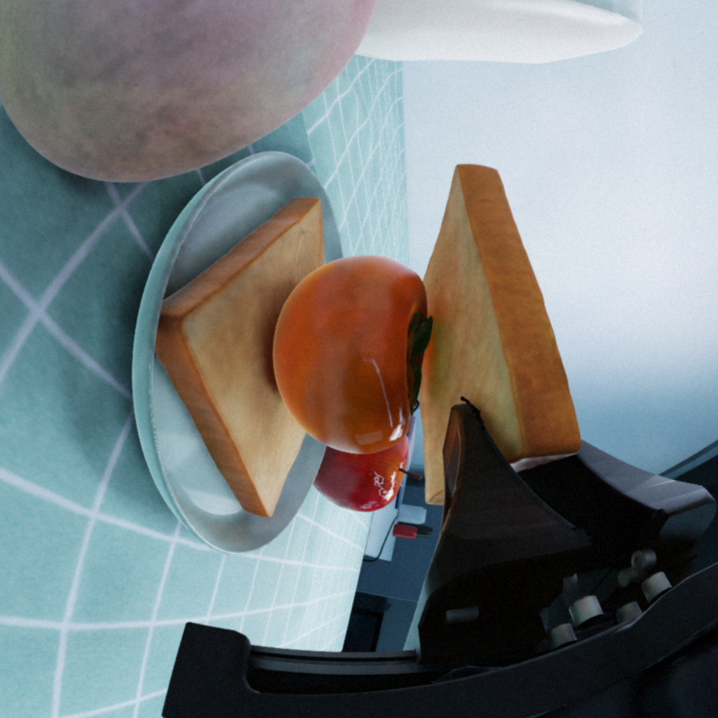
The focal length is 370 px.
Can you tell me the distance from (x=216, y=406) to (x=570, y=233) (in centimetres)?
75.0

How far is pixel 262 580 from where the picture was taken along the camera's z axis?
20.6cm

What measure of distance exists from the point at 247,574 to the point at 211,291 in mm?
171

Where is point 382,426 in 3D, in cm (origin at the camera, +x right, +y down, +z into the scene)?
(0.8, 2.3, 12.6)

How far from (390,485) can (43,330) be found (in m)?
0.225

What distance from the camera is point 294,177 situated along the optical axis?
15.9 cm

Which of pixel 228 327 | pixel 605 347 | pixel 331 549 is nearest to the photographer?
pixel 228 327

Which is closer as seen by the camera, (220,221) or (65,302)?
(65,302)

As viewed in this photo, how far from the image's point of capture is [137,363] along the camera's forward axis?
83 millimetres

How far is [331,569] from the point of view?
37.9 cm

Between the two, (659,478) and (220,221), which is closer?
(659,478)

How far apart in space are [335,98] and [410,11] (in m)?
0.177

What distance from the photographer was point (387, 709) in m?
0.031

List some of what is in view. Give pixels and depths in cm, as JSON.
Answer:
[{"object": "orange persimmon", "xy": [341, 327], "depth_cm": 12.0}]

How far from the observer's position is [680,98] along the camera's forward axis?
1.046ft

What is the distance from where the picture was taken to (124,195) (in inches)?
3.35

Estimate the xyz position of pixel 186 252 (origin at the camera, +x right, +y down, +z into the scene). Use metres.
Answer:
(-0.057, -0.035, 0.109)

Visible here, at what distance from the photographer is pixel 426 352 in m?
0.184
